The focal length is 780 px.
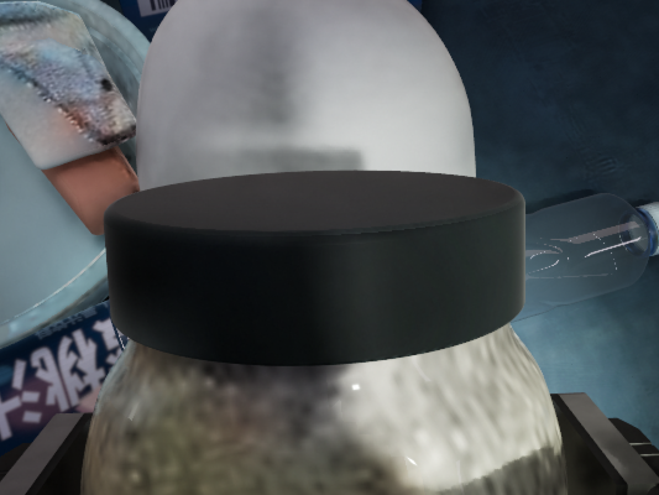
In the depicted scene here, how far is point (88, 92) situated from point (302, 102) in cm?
29.0

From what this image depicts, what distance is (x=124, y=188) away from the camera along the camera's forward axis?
487mm

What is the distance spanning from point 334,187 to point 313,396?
1.70 inches

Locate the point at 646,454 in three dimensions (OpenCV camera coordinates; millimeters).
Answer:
(51, 33, 124)

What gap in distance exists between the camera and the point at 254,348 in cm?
9.8

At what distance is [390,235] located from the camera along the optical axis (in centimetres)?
9.6

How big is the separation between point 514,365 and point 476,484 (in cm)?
2.2

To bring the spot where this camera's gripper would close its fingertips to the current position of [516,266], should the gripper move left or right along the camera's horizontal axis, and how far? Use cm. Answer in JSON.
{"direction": "right", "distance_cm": 2.8}

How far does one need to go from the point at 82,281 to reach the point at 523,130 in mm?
325

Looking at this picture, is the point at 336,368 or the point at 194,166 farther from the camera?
the point at 194,166

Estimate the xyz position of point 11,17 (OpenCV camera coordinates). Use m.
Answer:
(-0.202, -0.146, 0.505)

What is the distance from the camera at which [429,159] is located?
0.255 meters

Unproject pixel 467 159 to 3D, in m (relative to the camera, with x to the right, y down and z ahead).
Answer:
(0.050, -0.032, 0.279)

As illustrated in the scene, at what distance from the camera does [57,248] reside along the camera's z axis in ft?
1.685

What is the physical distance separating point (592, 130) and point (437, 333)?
1.641ft

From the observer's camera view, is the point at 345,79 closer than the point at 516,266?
No

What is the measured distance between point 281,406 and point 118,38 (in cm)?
43.0

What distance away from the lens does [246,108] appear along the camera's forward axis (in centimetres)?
24.8

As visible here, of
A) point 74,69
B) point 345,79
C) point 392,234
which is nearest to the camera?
point 392,234

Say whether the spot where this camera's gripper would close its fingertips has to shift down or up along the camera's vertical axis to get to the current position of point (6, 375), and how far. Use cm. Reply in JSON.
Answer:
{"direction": "down", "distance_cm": 2.8}

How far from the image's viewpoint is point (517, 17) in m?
0.610

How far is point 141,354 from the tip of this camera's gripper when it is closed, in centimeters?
4.8

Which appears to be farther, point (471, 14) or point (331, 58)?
point (471, 14)

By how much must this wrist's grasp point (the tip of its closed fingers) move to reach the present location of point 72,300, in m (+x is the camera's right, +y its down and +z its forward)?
(-0.128, -0.011, 0.247)

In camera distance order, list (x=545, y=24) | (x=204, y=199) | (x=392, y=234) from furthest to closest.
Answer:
(x=545, y=24)
(x=204, y=199)
(x=392, y=234)

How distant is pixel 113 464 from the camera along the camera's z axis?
0.365 ft

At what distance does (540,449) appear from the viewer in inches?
4.45
